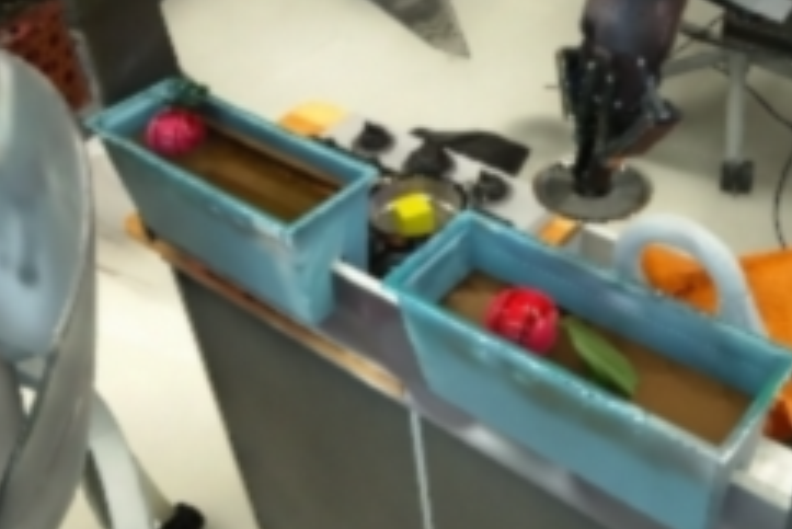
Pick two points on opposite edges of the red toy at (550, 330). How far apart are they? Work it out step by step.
Real size ≈ 10.7 cm
Edges: (493, 301), (637, 375)
Apparent size = √((637 − 493)² + (375 − 301)²) = 162 px
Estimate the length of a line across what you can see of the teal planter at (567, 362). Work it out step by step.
Real size ≈ 26.7 cm
Edges: (384, 276), (755, 450)
Apparent size = √((755 − 384)² + (450 − 276)²) = 410 px
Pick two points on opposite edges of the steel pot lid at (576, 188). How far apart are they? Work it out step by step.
Real size ≈ 9.9 cm
Edges: (532, 183), (650, 197)
Apparent size = √((650 − 532)² + (197 − 183)²) = 119 px
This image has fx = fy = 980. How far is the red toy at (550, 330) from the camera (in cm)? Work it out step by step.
Distance = focal length × real size / apparent size = 980 × 10.7 / 162 = 64.7 cm
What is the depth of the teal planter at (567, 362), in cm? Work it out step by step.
Distance = focal length × real size / apparent size = 980 × 26.7 / 410 = 63.8 cm
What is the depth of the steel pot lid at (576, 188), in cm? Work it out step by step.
Distance = focal length × real size / apparent size = 980 × 9.9 / 119 = 81.5 cm
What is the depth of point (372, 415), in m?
0.929
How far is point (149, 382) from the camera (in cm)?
164.0
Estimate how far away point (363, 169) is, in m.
0.787
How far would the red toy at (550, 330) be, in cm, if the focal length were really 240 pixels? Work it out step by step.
Distance = focal length × real size / apparent size = 240 × 10.7 / 162 = 15.9 cm
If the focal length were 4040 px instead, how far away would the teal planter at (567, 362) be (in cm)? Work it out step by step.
Distance = focal length × real size / apparent size = 4040 × 26.7 / 410 = 263.1 cm
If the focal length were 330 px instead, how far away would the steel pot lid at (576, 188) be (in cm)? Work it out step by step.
Distance = focal length × real size / apparent size = 330 × 9.9 / 119 = 27.5 cm
